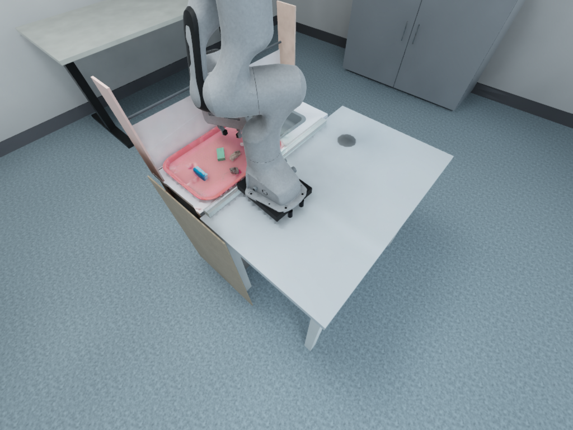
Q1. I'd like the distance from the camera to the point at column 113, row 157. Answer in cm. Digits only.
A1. 214

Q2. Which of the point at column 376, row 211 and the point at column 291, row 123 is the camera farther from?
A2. point at column 291, row 123

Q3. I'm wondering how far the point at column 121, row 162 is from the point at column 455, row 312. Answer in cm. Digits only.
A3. 253

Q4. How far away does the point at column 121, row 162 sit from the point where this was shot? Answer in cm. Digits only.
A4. 211

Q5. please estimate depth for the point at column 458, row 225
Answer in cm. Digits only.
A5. 171

